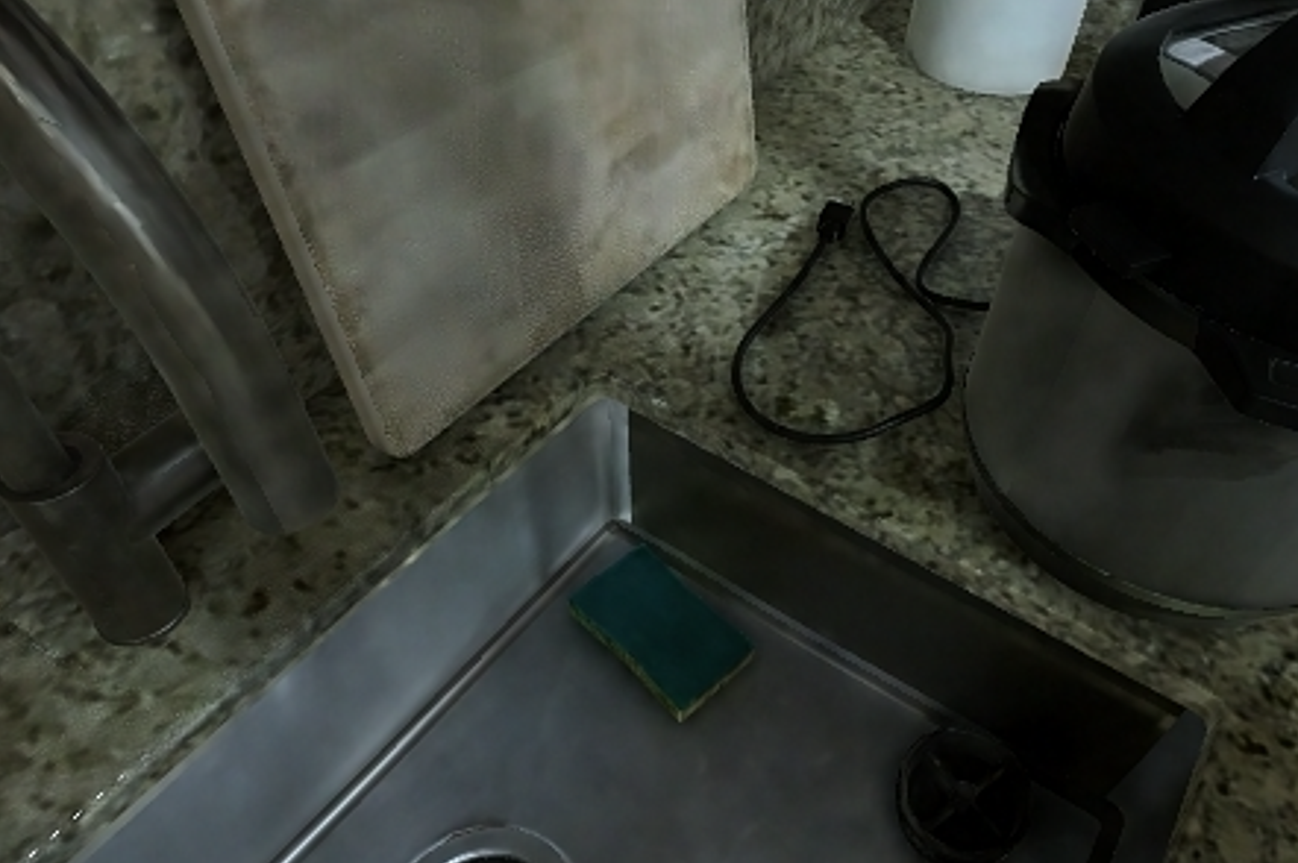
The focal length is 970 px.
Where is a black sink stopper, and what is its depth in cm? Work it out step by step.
Position in the image: (941, 779)
Opposite edges: (896, 799), (1032, 799)
Size in pixels = 1032 − 896 = 136 px
Actual size ≈ 8.2 cm
Distance = focal length × actual size / size in pixels = 970 × 8.2 / 136 = 58.5 cm
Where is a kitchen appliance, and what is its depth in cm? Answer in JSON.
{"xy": [1243, 526], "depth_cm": 42.9}
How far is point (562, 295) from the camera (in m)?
0.612
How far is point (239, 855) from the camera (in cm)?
51.1
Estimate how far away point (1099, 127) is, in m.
0.400
